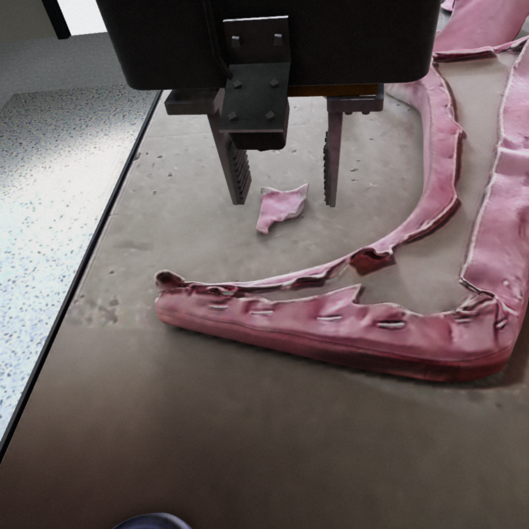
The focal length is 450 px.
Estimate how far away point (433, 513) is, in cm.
16.3
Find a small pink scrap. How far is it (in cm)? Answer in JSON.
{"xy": [291, 204], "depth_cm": 28.5}
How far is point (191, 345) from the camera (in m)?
0.22
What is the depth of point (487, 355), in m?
0.18
